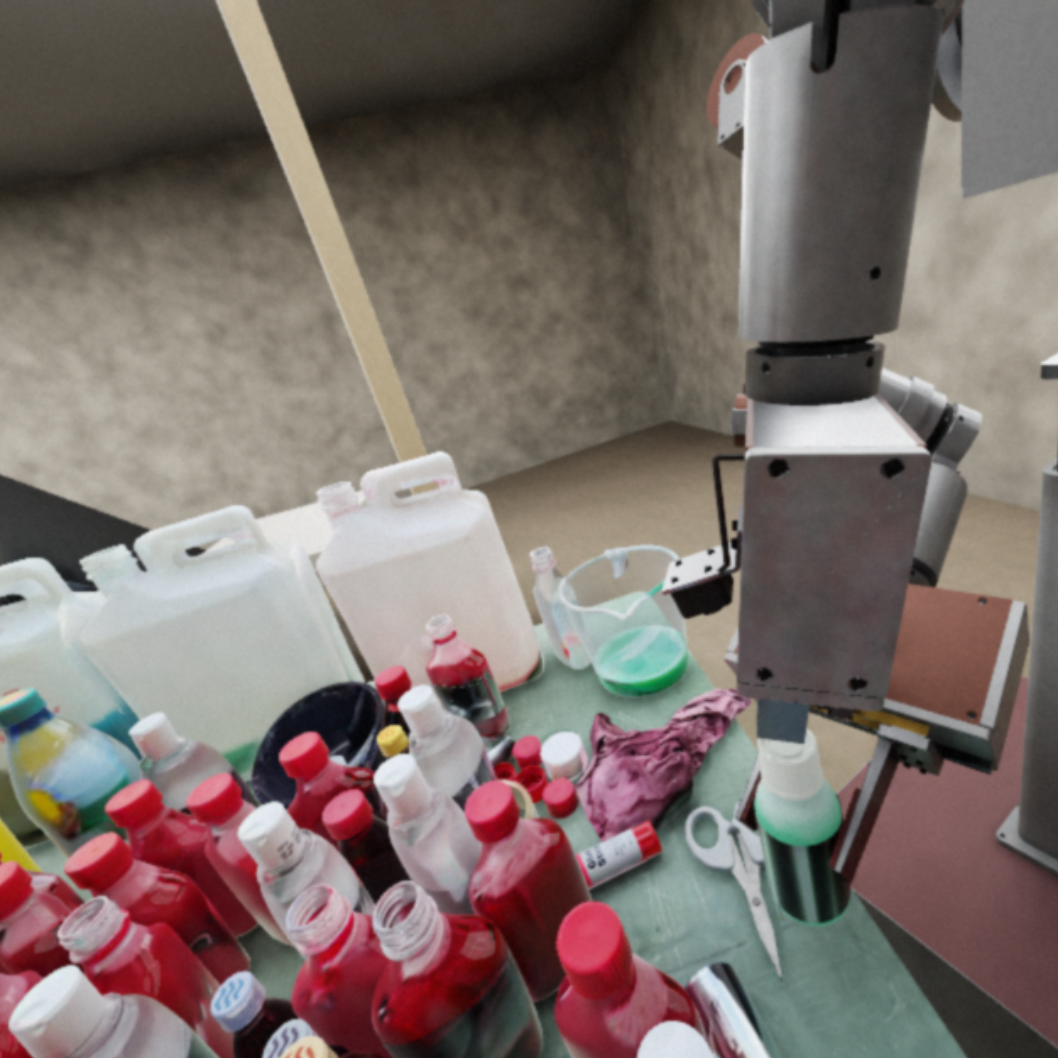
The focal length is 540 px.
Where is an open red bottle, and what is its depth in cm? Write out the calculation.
Location: (443, 996)
Opposite edges: (379, 981), (523, 981)
Span in the image = 523 − 379 = 144 px
Real span ≈ 8.2 cm
Distance from the camera = focal length × real span ÷ span in the image = 540 × 8.2 ÷ 144 = 30.8 cm
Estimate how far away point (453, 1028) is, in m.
0.289
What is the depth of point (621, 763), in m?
0.483
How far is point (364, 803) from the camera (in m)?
0.407
